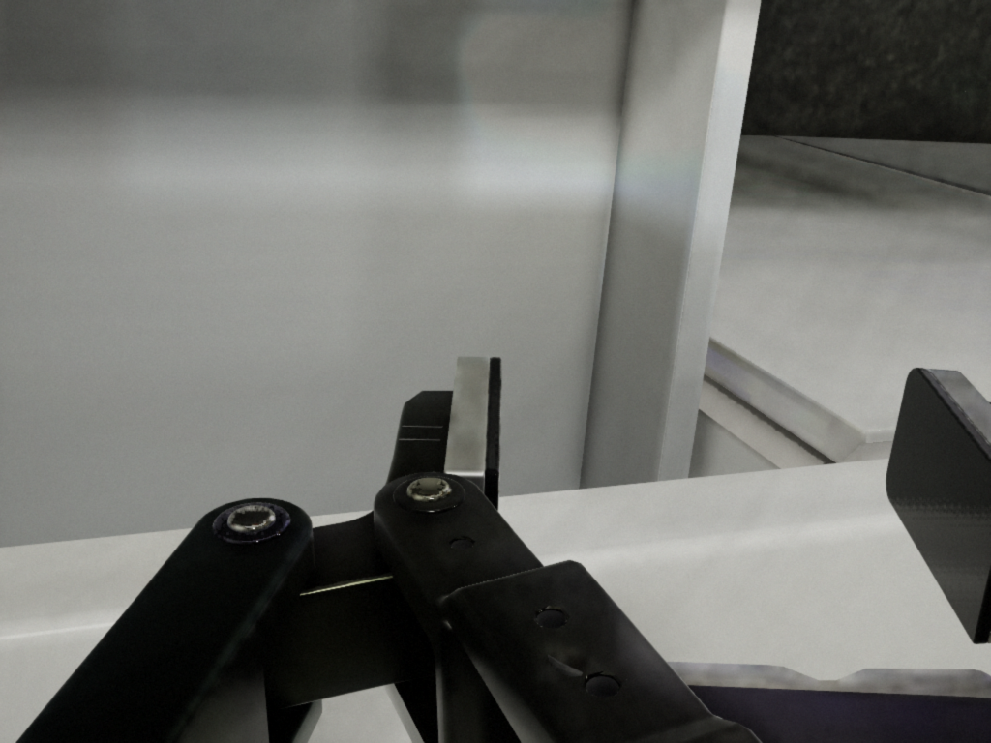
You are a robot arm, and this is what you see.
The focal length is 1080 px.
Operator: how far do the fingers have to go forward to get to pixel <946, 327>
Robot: Approx. 32 centimeters.
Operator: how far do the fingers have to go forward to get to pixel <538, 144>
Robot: Approx. 28 centimeters.
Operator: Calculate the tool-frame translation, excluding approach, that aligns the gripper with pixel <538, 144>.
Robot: Left 2 centimeters, then down 2 centimeters.
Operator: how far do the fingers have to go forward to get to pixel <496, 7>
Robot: Approx. 28 centimeters.
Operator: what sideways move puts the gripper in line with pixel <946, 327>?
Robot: Right 17 centimeters.
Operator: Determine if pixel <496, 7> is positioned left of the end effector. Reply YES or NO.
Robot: YES.
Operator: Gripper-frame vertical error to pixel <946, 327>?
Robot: Down 11 centimeters.
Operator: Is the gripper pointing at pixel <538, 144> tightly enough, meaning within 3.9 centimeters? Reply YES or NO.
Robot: YES.
